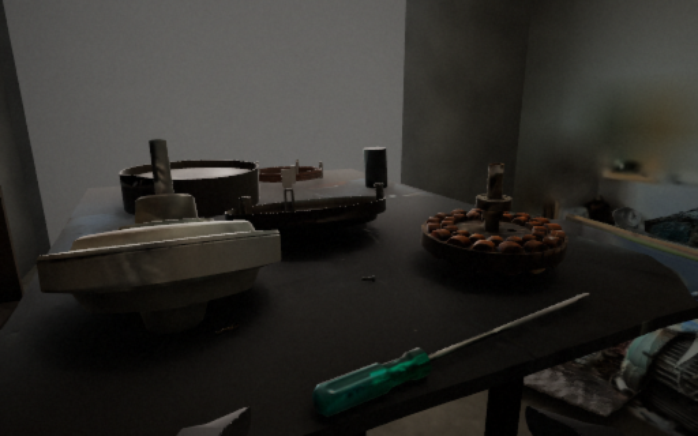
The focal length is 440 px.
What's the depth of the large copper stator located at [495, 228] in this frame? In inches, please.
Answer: ~18 in
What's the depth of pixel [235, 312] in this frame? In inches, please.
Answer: ~15 in
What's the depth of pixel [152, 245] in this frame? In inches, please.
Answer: ~11 in
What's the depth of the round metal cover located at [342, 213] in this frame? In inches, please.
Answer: ~19 in
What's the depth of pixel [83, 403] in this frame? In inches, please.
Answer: ~11 in
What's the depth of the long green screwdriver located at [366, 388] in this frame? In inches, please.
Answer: ~10 in
